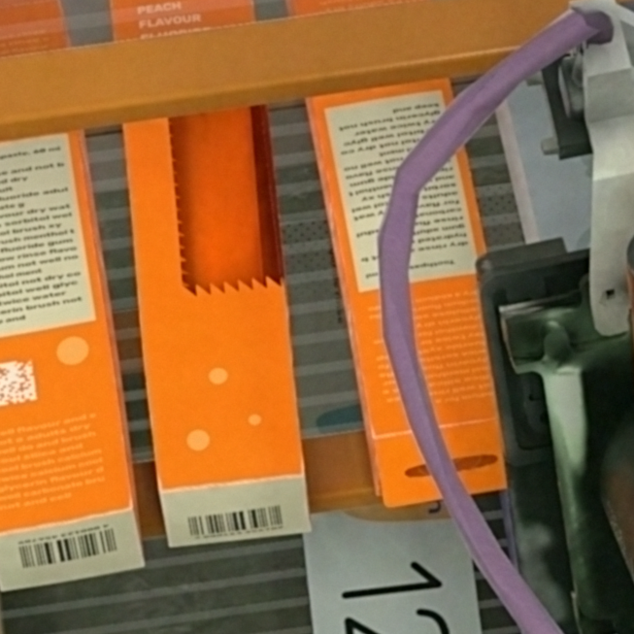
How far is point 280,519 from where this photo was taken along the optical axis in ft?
4.034

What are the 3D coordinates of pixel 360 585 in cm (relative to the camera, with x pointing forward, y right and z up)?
(133.5, 1.2, -7.5)

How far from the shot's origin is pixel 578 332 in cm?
110.1

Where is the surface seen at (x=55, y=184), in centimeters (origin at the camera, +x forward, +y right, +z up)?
(126.0, -6.8, 3.5)

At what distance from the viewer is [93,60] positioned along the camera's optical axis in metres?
1.155

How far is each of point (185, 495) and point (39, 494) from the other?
0.037 metres

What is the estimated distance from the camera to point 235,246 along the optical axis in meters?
1.258

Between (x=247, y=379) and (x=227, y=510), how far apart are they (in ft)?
0.112

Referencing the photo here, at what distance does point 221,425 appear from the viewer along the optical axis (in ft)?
4.003

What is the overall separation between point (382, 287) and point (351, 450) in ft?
0.822

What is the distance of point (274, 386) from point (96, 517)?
57 millimetres

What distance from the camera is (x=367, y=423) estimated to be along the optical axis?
1236mm

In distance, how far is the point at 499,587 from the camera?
955mm

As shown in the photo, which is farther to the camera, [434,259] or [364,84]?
[434,259]

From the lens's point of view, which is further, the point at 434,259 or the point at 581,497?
the point at 434,259

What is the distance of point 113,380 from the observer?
122.9 cm
